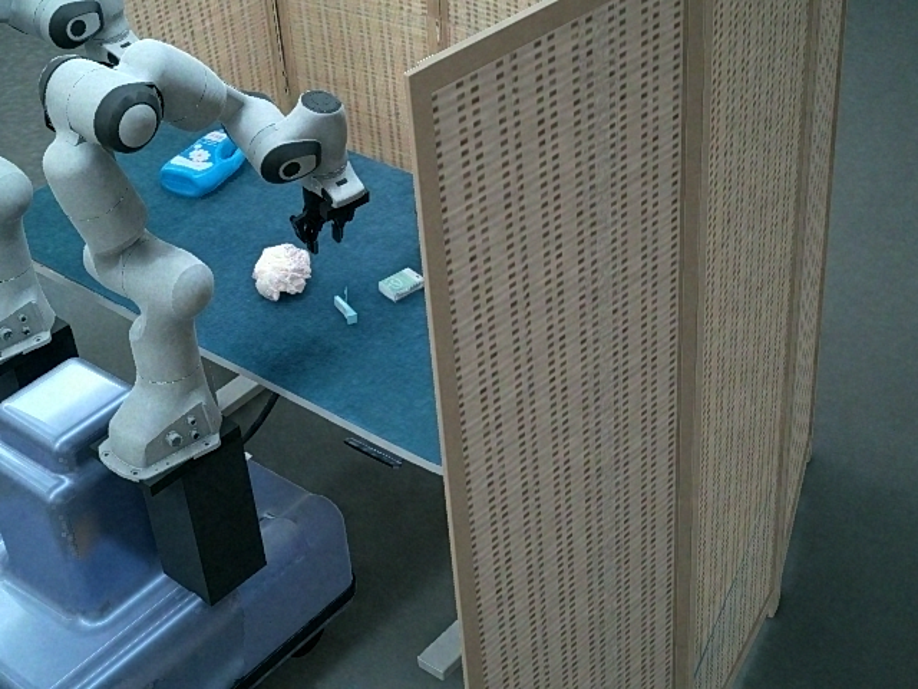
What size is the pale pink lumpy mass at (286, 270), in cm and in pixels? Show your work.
True size ~ 11.9 cm
Endpoints: (252, 278), (309, 265)
Size in the image = sqrt((309 - 252)**2 + (278 - 265)**2) = 58 px
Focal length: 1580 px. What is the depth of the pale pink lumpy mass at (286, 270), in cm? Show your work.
Distance = focal length * true size / size in the image = 1580 * 11.9 / 58 = 324.2 cm
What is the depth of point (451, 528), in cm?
207.9
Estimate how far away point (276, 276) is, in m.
3.08
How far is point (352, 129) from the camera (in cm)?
406.3
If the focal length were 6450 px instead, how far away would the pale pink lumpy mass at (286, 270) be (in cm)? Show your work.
Distance = focal length * true size / size in the image = 6450 * 11.9 / 58 = 1323.4 cm
